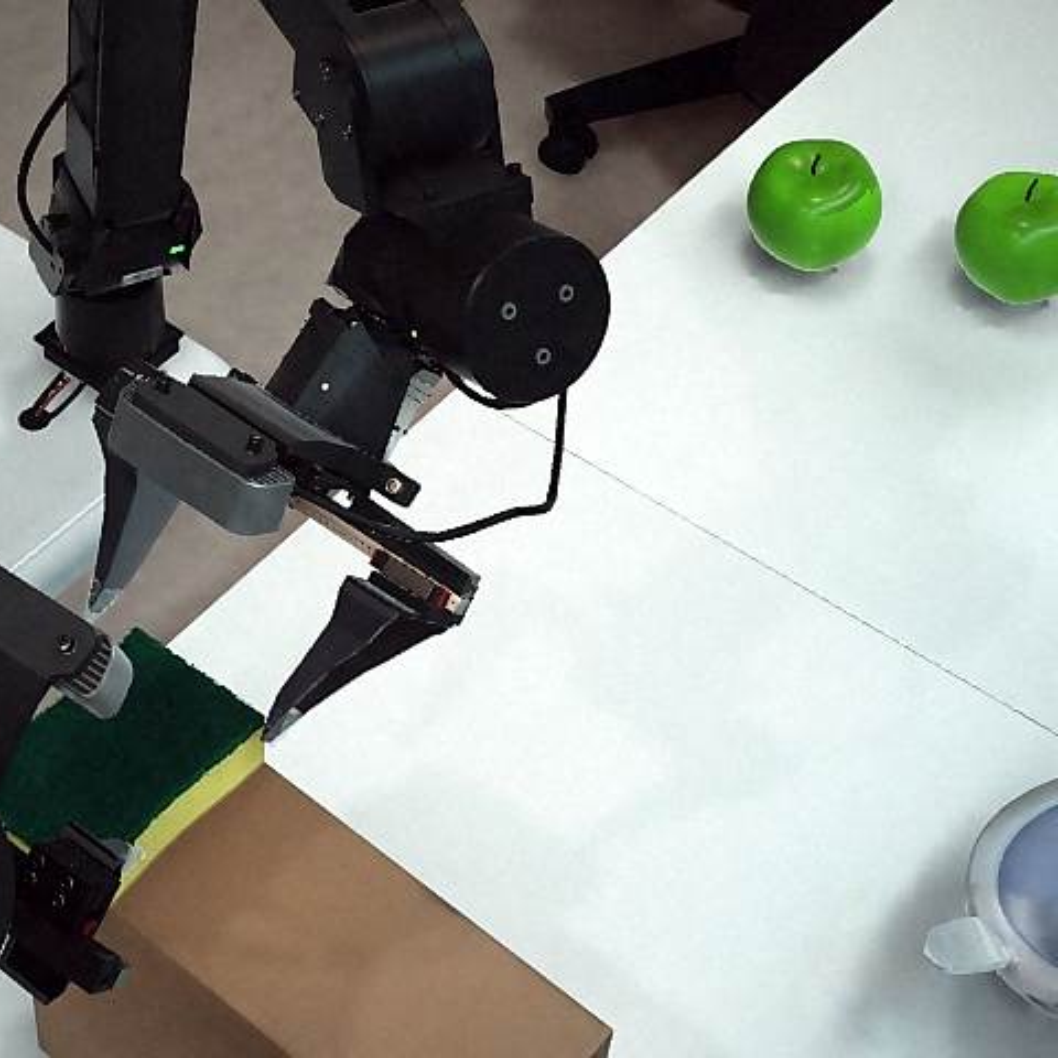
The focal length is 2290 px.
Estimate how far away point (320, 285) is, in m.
2.495
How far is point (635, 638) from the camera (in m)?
1.203
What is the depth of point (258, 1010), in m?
0.856
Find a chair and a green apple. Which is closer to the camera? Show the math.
Chair: at (620, 89), depth ≈ 257.7 cm
Green apple: at (810, 179), depth ≈ 136.0 cm
Compare the depths: 136.0 < 257.7
Closer: green apple
